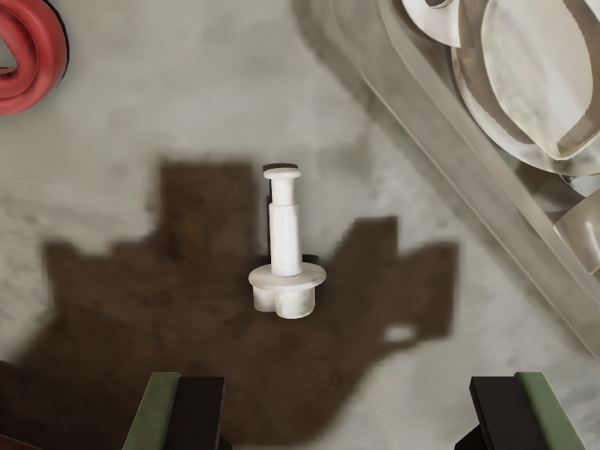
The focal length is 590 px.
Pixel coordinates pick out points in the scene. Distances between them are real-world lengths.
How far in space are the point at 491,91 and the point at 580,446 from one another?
88 mm

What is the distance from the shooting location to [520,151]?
0.15 metres

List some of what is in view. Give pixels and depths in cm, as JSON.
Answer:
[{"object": "small white cutter", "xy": [281, 287], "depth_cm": 15.6}]

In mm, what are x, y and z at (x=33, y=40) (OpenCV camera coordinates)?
(-64, -44, 140)

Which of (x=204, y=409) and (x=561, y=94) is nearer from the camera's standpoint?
(x=204, y=409)

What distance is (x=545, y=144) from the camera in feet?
0.43

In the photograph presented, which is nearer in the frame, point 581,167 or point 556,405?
point 556,405

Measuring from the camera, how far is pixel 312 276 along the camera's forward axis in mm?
162

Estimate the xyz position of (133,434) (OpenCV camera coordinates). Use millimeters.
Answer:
(-25, 31, 87)

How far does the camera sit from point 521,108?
13.5 cm

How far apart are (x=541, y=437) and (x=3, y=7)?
0.14 m

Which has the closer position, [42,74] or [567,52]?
[567,52]

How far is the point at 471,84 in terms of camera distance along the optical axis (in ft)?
0.48

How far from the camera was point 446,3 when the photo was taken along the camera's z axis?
0.459ft

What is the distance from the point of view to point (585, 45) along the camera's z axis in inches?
4.61

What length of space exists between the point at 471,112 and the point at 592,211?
3.9 cm

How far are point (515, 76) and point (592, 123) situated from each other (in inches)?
0.78

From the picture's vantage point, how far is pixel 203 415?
91mm
